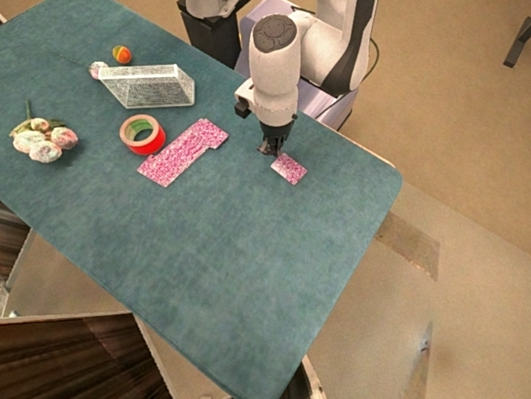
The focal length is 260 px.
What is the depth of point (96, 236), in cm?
64.8
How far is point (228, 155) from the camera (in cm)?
74.6
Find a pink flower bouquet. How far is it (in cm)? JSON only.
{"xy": [40, 147], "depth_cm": 63.3}
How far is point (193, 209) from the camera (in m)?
0.685
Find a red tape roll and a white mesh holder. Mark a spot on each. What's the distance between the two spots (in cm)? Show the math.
Red tape roll: at (142, 121), depth ≈ 73.3 cm
White mesh holder: at (120, 70), depth ≈ 68.2 cm
Offset across the image ≈ 12.1 cm
Depth offset = 73.3 − 68.2 = 5.1 cm
Straight-line distance = √(offset across the image² + depth offset²) = √(12.1² + 5.1²) = 13.1 cm
